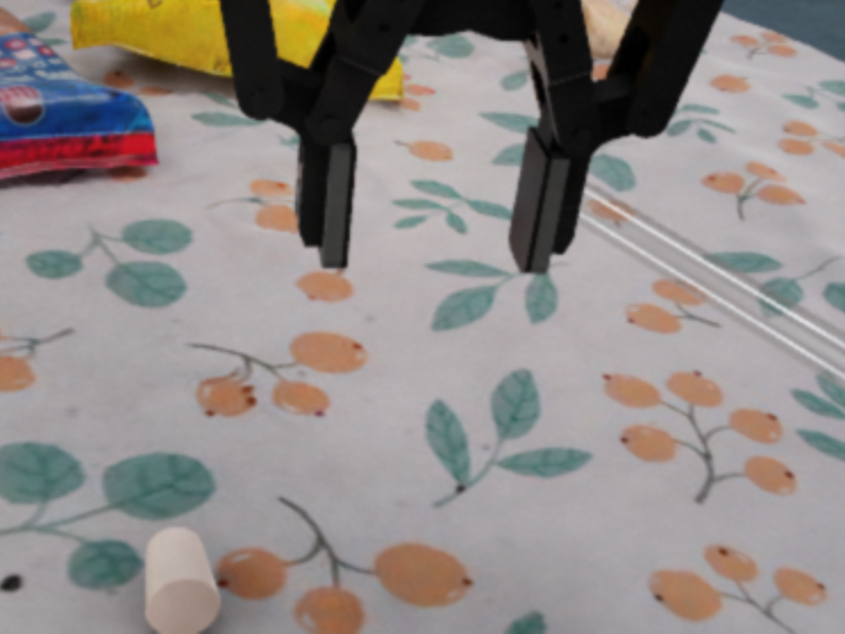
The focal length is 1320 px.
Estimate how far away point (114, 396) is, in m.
0.460
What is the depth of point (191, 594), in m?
0.359
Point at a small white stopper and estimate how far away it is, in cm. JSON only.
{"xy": [173, 610], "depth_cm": 35.9}
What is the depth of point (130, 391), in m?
0.464
